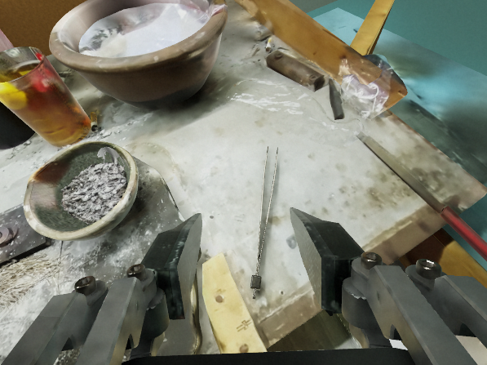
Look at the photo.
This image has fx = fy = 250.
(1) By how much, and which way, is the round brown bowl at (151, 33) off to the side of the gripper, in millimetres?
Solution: left: 128
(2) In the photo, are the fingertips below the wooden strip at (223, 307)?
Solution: no
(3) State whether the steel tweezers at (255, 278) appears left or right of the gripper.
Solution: right
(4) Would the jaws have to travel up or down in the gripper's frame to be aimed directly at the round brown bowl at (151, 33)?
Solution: up
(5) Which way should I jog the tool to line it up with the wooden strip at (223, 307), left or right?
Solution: left
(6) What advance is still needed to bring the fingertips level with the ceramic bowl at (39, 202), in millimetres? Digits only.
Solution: 74
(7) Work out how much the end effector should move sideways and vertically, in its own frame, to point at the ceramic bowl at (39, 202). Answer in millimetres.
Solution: left: 181; down: 21
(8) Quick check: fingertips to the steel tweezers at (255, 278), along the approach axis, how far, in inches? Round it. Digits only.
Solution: 3
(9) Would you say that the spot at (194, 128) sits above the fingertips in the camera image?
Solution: yes
